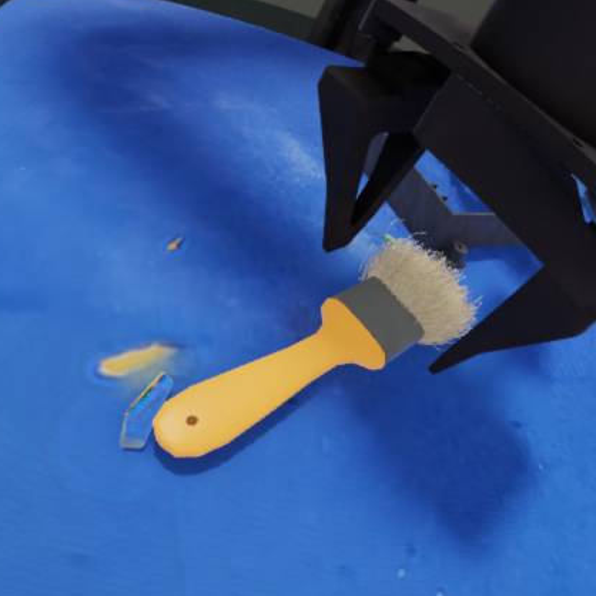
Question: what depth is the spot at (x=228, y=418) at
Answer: It's roughly 145 millimeters from the lens.

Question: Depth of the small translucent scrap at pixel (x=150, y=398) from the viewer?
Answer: Its depth is about 146 millimeters.

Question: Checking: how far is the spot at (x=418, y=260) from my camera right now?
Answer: I'd say 220 millimeters.

